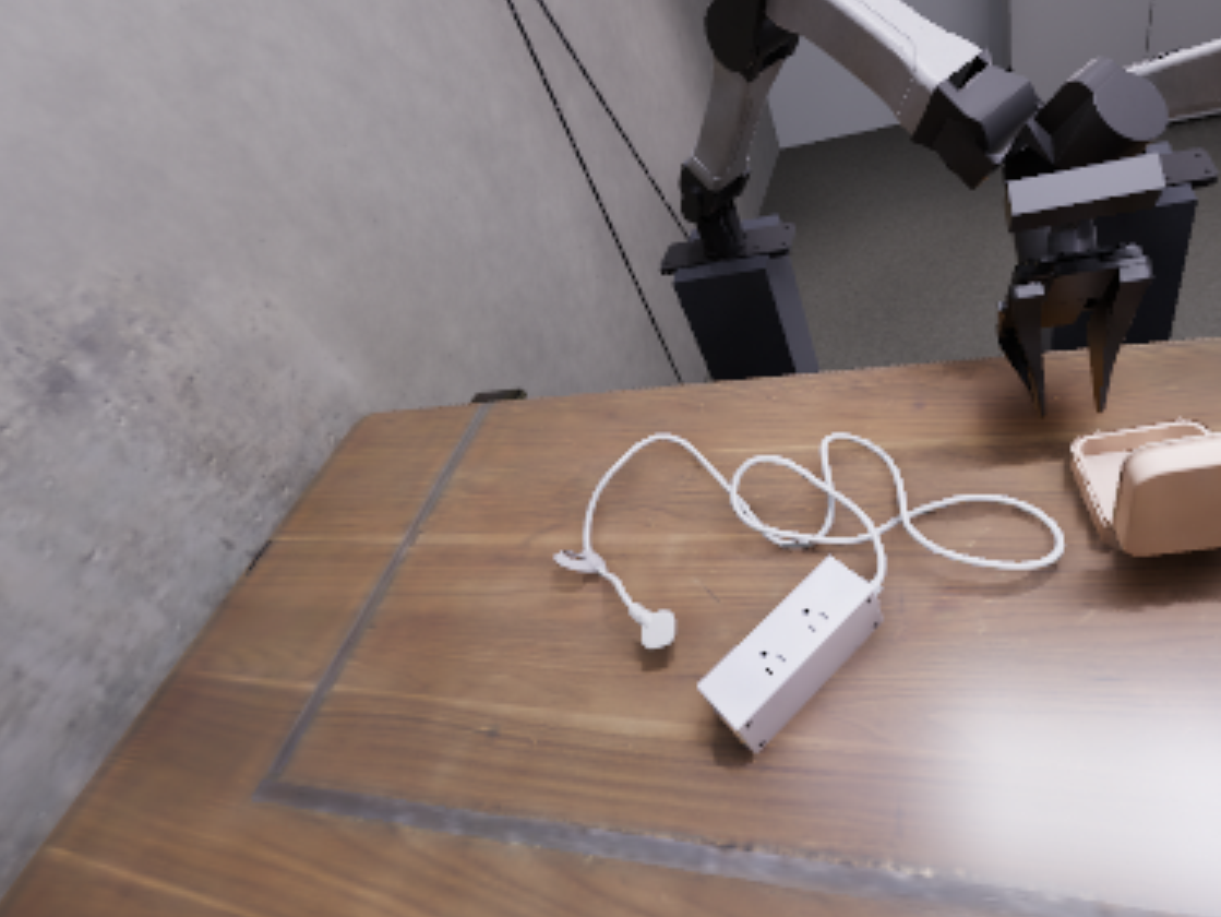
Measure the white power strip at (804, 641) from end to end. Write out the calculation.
Real span: about 14.0 cm
Opposite edges: (723, 723), (864, 583)
Span in pixels = sqrt((864 - 723)^2 + (723 - 583)^2) = 199 px
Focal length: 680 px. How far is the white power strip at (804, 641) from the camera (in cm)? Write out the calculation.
Depth = focal length * real span / span in pixels = 680 * 14.0 / 199 = 47.8 cm
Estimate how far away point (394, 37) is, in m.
1.084
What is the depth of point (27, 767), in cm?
63.4
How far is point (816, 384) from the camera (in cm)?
73.5
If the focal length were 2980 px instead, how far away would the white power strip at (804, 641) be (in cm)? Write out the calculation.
Depth = focal length * real span / span in pixels = 2980 * 14.0 / 199 = 209.6 cm
